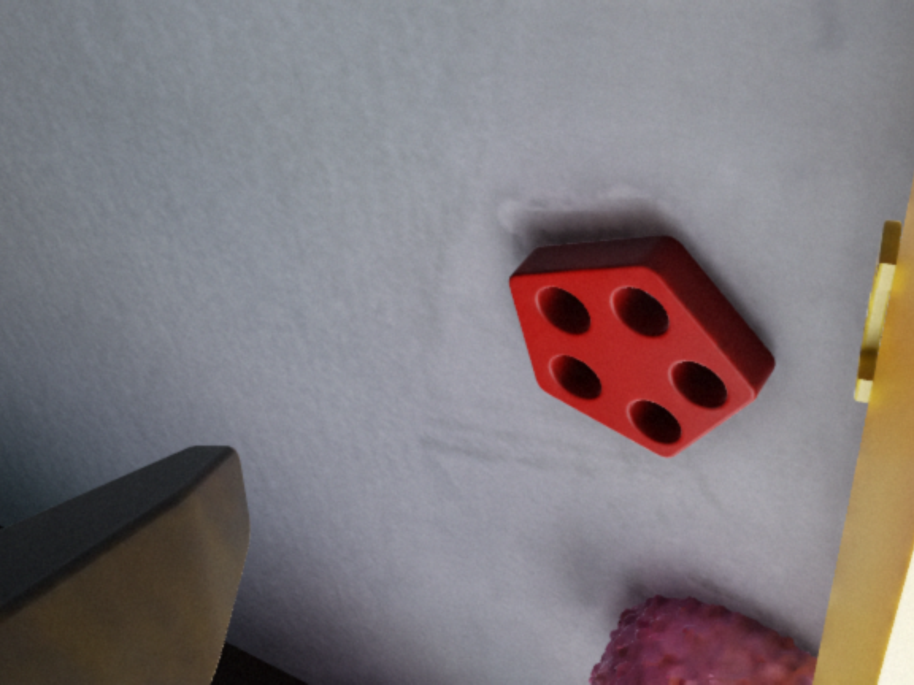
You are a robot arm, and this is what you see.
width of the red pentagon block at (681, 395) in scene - 0.049 m
